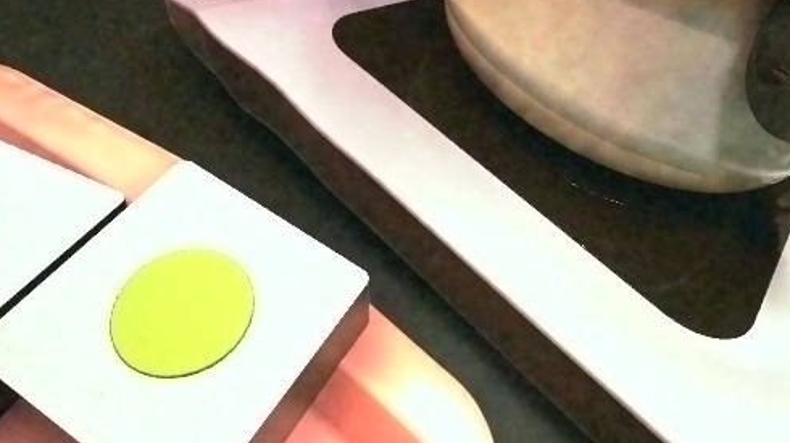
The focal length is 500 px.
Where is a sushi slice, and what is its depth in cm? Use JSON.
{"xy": [189, 377], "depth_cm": 6.5}
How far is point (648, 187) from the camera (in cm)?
11.4
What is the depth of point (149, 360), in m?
0.065
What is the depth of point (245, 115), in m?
0.141
